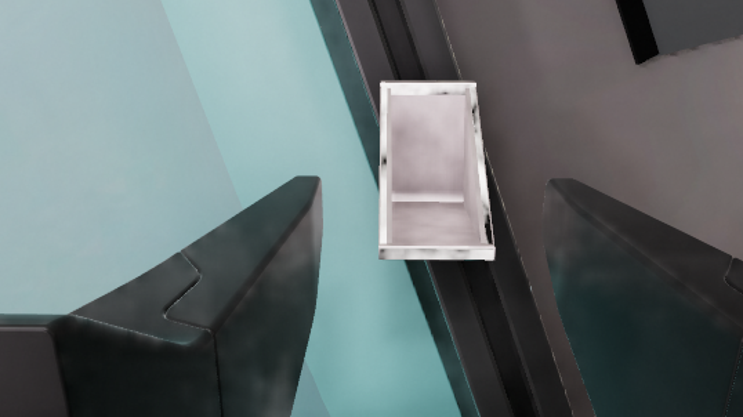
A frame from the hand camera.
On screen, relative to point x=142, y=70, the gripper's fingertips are lower.
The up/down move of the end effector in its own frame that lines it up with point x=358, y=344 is 2 inches down.
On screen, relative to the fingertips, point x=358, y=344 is lower.
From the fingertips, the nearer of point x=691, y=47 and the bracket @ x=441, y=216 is the bracket @ x=441, y=216.
